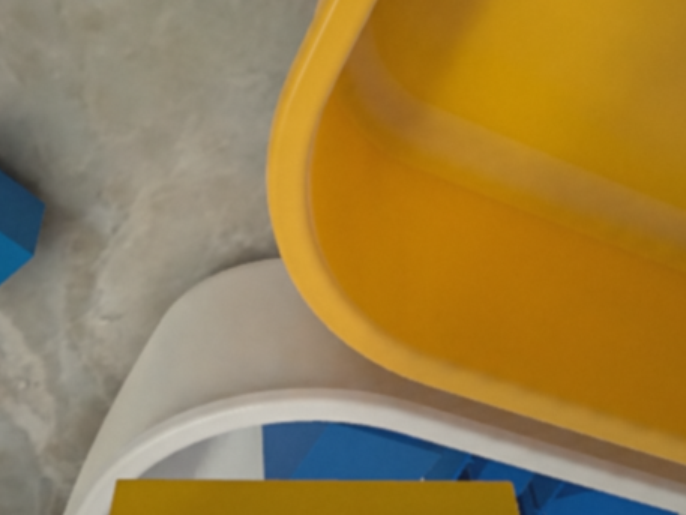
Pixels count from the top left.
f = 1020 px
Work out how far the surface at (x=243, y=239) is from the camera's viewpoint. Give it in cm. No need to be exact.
I'd estimate 25 centimetres.
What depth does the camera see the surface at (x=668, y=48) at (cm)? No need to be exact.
It's roughly 23 centimetres from the lens.
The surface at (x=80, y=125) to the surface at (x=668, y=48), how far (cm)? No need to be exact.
That's roughly 13 centimetres.
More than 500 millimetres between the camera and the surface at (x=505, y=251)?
no
